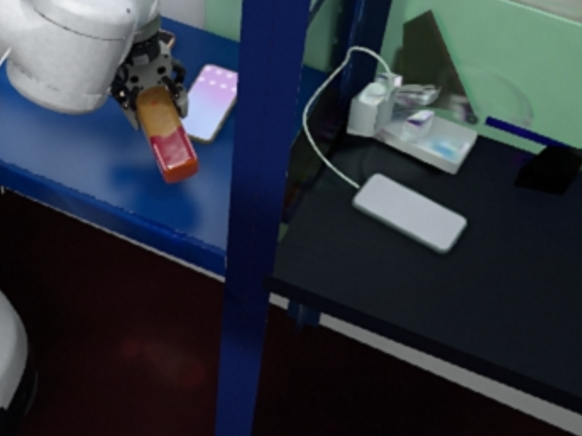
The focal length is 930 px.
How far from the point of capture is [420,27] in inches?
55.36

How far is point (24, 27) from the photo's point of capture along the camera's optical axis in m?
0.84

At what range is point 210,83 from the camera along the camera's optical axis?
1.50m

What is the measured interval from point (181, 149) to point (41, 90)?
44.3 cm

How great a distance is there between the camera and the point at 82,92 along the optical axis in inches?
34.27

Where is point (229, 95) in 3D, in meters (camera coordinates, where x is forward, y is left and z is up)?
(1.484, 0.099, 0.193)

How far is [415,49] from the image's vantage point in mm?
1439

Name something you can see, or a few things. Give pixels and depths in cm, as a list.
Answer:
- tea bottle (176, 161): 128.7 cm
- dark flat panel (433, 59): 143.8 cm
- white adapter (362, 110): 138.6 cm
- phone (369, 200): 137.8 cm

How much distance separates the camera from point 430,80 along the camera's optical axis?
4.818 ft

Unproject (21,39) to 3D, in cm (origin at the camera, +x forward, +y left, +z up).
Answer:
(84.1, 24.4, 16.1)

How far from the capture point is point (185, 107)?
1310 mm

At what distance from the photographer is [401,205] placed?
137.8 cm
